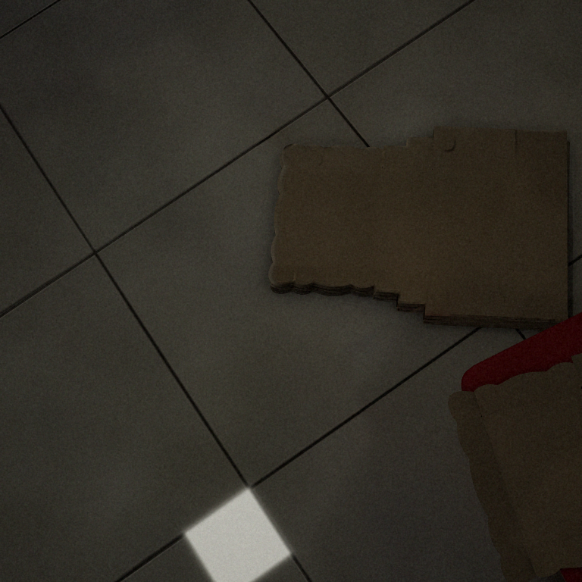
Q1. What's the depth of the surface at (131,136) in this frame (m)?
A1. 1.42m

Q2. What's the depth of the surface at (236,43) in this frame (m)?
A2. 1.45m

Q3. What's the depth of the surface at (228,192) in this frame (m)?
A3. 1.37m

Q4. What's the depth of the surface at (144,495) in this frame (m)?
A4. 1.25m

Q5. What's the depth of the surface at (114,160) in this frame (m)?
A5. 1.41m

